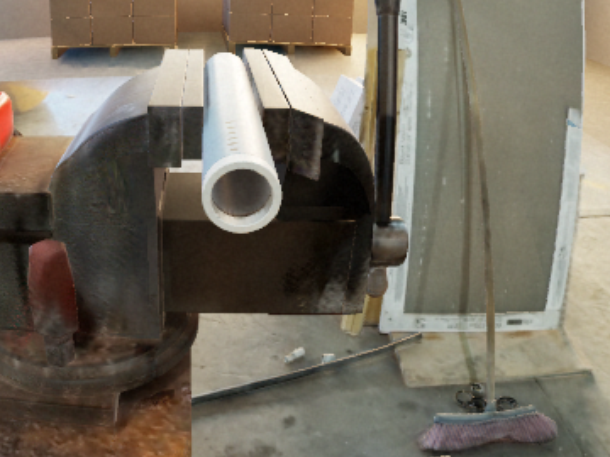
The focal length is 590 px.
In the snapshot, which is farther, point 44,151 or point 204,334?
point 204,334

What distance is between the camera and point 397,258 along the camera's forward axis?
36.6cm

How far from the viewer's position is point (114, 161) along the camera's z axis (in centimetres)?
27.3

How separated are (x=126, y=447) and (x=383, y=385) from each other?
1.296 meters

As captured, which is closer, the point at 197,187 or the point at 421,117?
the point at 197,187

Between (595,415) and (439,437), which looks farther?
(595,415)

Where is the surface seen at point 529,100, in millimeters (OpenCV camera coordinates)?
(647, -345, 1584)

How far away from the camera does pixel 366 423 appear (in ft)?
4.570

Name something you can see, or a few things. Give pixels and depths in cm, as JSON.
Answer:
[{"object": "broom", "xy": [504, 425], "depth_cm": 132.9}, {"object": "bench vise", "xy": [88, 288], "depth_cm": 31.4}, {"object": "white pipe", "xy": [271, 205], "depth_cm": 19.9}, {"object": "long grey pipe", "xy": [265, 381], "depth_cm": 146.5}]

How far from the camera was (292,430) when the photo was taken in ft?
4.443

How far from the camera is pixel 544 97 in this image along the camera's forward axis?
62.43 inches

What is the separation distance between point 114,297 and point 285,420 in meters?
1.147

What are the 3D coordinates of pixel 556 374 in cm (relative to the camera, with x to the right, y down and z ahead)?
(73.0, 41.7, 157.4)

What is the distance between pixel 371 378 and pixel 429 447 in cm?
28.9

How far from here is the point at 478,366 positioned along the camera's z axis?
158.8 centimetres

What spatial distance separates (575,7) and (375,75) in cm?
64.7

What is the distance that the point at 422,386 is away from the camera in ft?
5.008

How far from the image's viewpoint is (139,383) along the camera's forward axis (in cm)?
32.4
